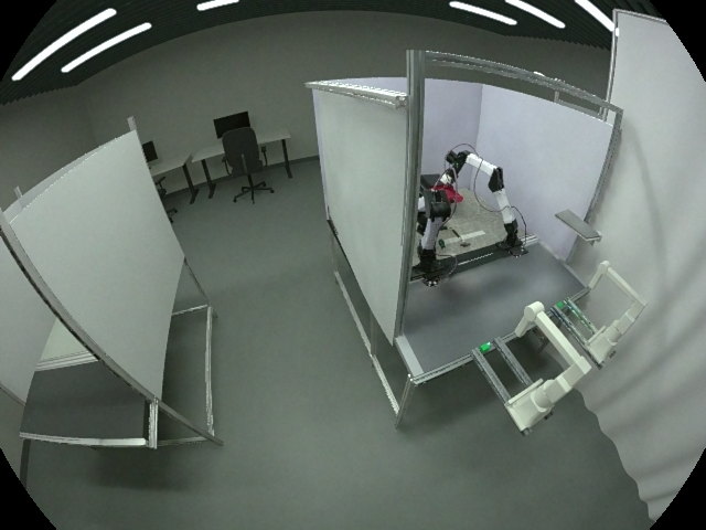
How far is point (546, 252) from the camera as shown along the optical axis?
140.9 cm

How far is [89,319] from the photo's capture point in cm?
60.8

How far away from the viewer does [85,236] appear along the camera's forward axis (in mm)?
653

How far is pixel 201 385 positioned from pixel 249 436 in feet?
1.839

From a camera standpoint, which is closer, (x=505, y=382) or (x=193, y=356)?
(x=505, y=382)

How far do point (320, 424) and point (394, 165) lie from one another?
1.496 m

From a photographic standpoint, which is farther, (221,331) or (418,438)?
(221,331)

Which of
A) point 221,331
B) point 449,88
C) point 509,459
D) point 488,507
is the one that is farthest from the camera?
point 221,331

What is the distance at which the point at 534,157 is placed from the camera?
1369 mm

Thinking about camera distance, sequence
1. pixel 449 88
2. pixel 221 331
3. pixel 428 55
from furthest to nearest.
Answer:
pixel 221 331 → pixel 449 88 → pixel 428 55

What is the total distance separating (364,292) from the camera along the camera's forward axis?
1329mm

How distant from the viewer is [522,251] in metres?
1.411

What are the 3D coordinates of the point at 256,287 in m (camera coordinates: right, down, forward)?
(-0.887, 0.208, 2.405)

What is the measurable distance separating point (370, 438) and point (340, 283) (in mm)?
1195

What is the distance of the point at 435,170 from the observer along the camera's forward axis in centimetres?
189.8

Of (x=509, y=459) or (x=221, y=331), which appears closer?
(x=509, y=459)

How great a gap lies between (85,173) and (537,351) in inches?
110.24

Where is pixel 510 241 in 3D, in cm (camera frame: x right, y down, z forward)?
(91.9, -13.9, 141.6)

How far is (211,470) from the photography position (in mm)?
1187

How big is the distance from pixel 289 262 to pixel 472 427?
213.9 cm

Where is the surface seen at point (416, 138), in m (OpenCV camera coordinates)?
(0.146, -0.290, 0.572)

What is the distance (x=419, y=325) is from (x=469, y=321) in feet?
0.736

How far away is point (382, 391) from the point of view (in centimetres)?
162.6
